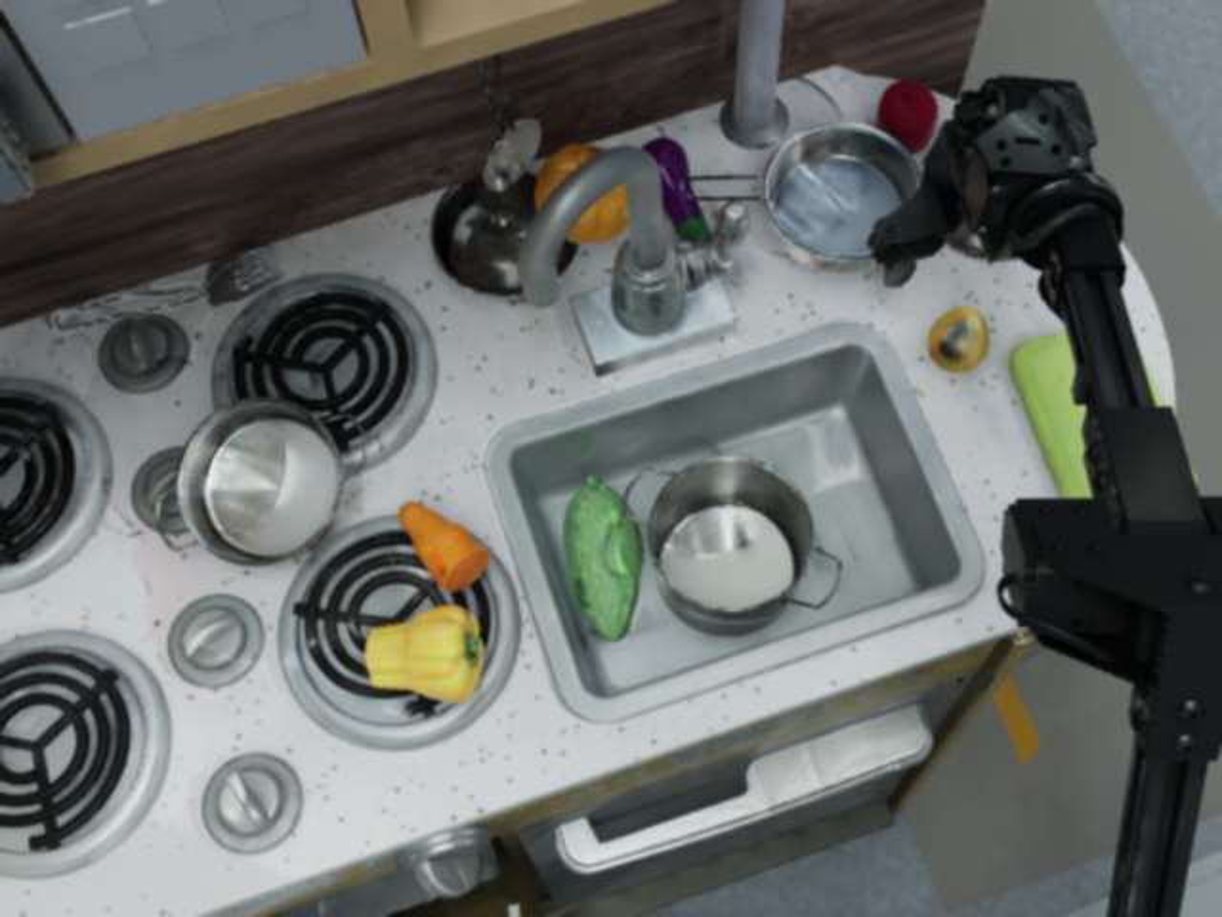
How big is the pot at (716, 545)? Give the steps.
Real span ≈ 10.6 cm
Edge pixels: (695, 462), (772, 622)
Span in pixels = √((772 − 695)² + (622 − 462)²) = 178 px
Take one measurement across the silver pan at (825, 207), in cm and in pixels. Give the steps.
Real span ≈ 8.2 cm
Edge pixels: (772, 232), (834, 122)
Span in pixels = √((834 − 772)² + (232 − 122)²) = 126 px
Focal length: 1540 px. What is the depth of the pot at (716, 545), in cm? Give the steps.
Distance from the camera = focal length × real span / span in pixels = 1540 × 10.6 / 178 = 91.7 cm
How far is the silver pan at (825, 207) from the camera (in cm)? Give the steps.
Distance from the camera = focal length × real span / span in pixels = 1540 × 8.2 / 126 = 100.2 cm
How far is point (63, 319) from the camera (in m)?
0.970
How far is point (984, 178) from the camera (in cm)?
66.0
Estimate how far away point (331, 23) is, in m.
0.453
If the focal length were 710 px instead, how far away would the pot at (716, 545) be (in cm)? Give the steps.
Distance from the camera = focal length × real span / span in pixels = 710 × 10.6 / 178 = 42.3 cm
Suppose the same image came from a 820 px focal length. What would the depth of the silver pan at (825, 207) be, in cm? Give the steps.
Distance from the camera = focal length × real span / span in pixels = 820 × 8.2 / 126 = 53.4 cm
